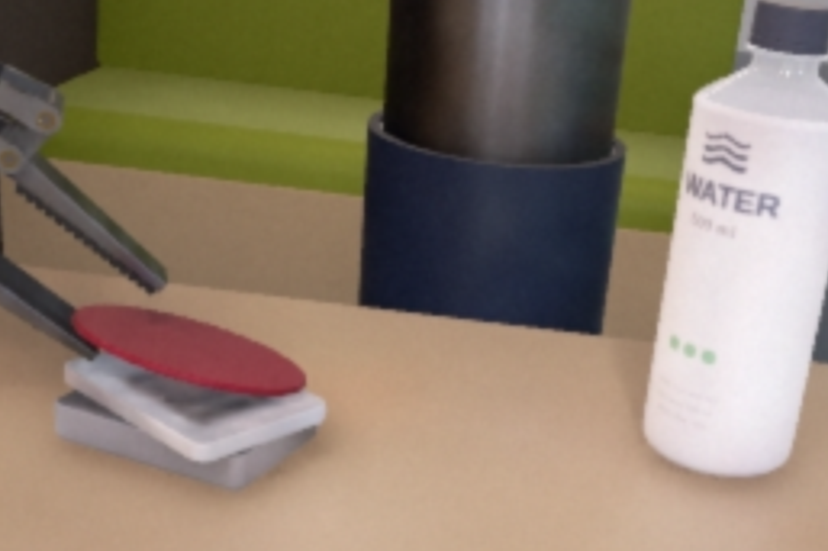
Roughly how long would you say the white water bottle located at [778, 252] is, in inches?
Answer: 6.8
The white water bottle located at [778, 252] — depth, in inches?
Answer: 19.1
For this image, determine the depth of the red round coaster. Answer in inches.
Answer: 19.3
From the red round coaster located at [262, 375], how far is the small gray box located at [120, 436], in inches?
Answer: 2.3
gripper aperture needed for the white water bottle located at [778, 252], in inches?
Answer: 2.5
